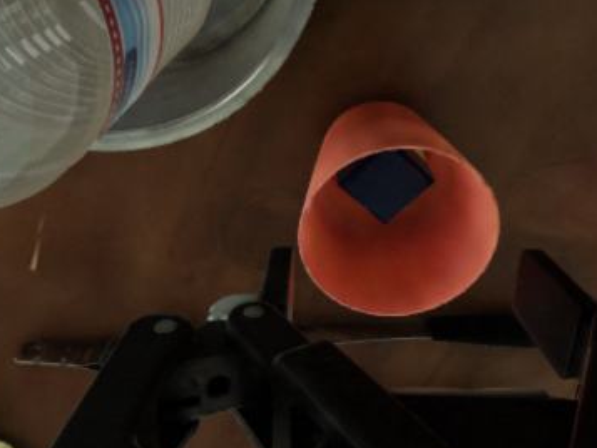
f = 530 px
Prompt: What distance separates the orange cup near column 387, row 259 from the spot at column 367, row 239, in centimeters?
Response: Looks like 1.6 cm.

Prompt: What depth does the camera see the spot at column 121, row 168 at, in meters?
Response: It's about 0.284 m away.

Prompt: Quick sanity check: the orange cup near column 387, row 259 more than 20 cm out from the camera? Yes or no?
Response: yes

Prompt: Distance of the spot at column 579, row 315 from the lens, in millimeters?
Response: 127 mm or so.

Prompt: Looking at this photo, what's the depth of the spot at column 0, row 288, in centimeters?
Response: Its depth is about 32.7 cm.

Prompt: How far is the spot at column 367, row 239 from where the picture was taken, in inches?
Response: Depth: 10.1 in.

